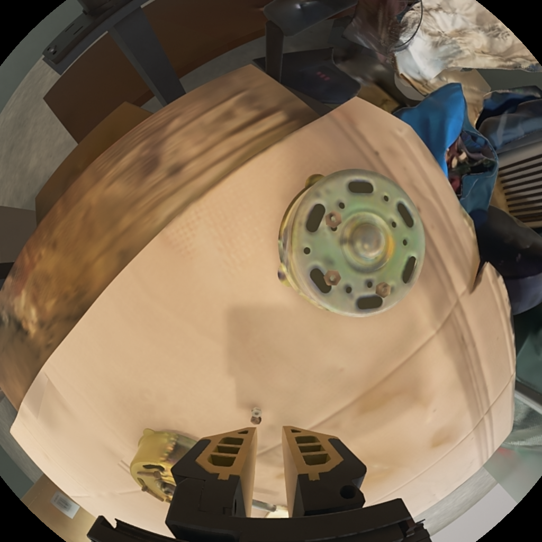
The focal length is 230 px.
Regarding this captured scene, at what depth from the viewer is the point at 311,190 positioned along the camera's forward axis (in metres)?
0.104

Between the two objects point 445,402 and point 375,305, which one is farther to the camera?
point 445,402

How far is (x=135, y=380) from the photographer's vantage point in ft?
0.467

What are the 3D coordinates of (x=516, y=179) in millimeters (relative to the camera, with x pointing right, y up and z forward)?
(668, 250, 344)

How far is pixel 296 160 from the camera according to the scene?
0.434 feet

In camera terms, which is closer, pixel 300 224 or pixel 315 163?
pixel 300 224

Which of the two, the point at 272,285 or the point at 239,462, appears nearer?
the point at 239,462

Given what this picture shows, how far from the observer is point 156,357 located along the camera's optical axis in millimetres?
141

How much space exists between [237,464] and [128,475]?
22.6 centimetres

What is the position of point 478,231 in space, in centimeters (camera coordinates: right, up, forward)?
(51.6, 9.8, 41.6)

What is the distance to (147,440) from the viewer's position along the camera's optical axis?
0.139m

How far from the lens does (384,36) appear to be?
298 mm

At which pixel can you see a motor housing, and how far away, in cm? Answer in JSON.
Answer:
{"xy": [376, 231], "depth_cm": 10.0}

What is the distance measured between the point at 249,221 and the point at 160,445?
0.181 metres

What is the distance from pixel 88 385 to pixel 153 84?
0.413 meters

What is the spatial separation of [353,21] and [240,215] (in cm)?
58.8

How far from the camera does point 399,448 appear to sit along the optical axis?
0.498 ft

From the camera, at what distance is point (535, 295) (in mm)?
239
